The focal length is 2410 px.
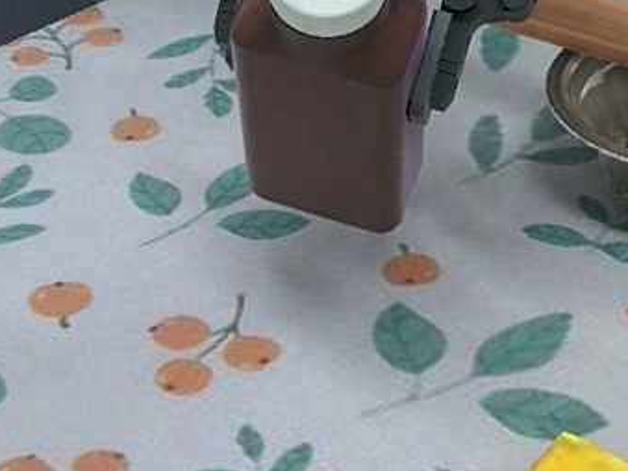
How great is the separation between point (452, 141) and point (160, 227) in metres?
0.132

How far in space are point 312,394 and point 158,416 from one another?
5.6cm

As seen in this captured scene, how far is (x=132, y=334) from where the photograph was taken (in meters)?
0.908

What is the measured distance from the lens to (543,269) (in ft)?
3.038

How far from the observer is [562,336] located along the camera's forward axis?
889mm

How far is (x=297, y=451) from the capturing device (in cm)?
84.2

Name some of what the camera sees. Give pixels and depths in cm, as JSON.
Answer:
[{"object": "dark purple juice bottle", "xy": [362, 78], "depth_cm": 80.2}, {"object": "steel bowl", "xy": [604, 88], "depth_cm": 98.6}]

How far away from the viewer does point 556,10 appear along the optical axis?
0.967 meters

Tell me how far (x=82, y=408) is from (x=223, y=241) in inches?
4.55

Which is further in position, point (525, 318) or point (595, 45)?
point (595, 45)

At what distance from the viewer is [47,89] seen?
3.507 feet

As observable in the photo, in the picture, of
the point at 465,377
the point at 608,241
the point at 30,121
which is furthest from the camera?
the point at 30,121

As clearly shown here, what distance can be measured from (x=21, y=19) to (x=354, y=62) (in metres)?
0.540

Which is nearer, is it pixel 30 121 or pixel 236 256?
pixel 236 256

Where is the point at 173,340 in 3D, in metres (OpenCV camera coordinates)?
(-0.053, 0.039, 0.904)

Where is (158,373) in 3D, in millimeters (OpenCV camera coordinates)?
(-57, 51, 886)

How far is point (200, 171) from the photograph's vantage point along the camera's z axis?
3.290 ft

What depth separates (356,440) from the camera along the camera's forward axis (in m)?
0.845
